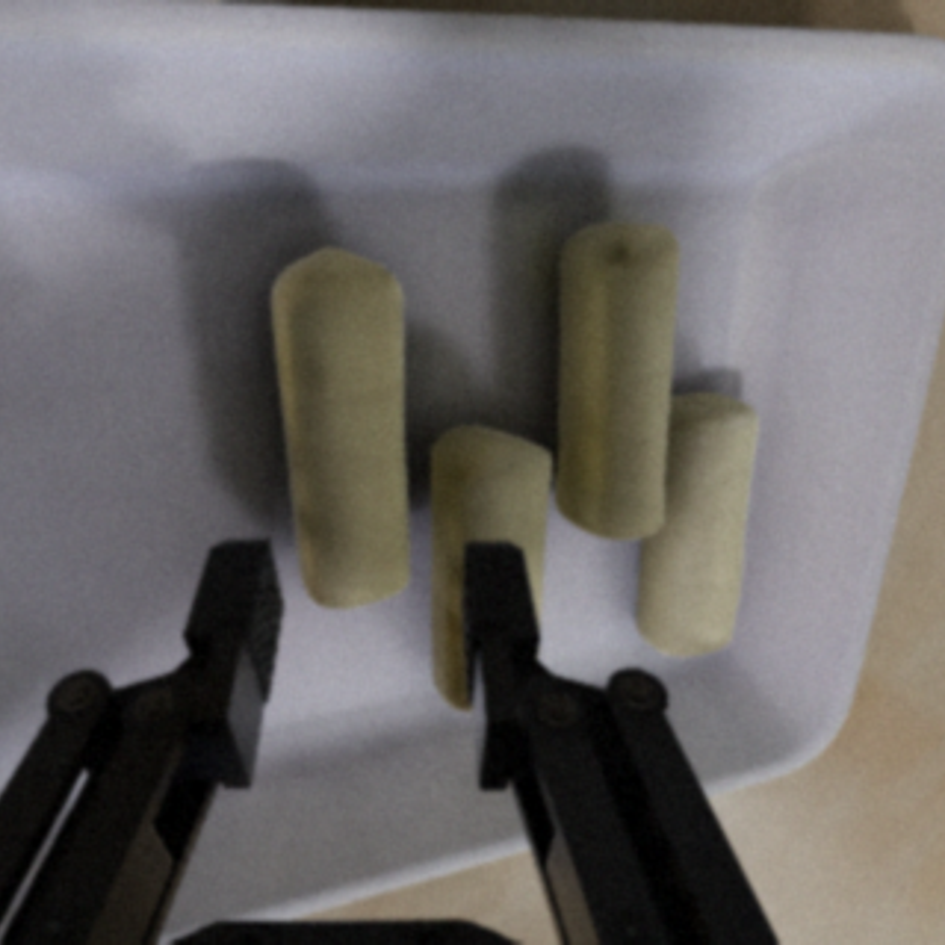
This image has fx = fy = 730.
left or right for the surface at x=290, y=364 left
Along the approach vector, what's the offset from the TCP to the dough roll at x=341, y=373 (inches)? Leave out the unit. 1.2
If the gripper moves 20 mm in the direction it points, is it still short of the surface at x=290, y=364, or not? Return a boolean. true
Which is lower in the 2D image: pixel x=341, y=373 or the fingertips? the fingertips
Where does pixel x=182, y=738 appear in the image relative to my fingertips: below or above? below
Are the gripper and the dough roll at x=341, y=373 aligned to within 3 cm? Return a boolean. true
